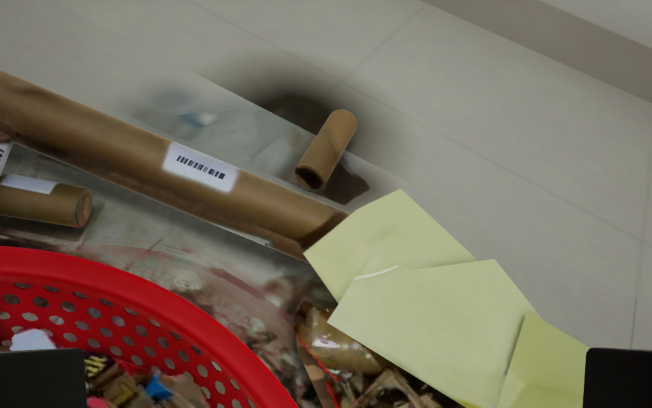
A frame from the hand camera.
[INFO] gripper approach offset of the red basket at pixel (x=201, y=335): 25 centimeters
[INFO] the red basket side relative to gripper (left/right): left
[INFO] range to the spot at pixel (x=80, y=340) from gripper tips: 36 centimeters
[INFO] the spot at pixel (x=170, y=379) observed depth: 37 centimeters
[INFO] left/right shift for the spot at pixel (x=180, y=324): 10 centimeters left
[INFO] the spot at pixel (x=170, y=379) L/R of the fingertips: left
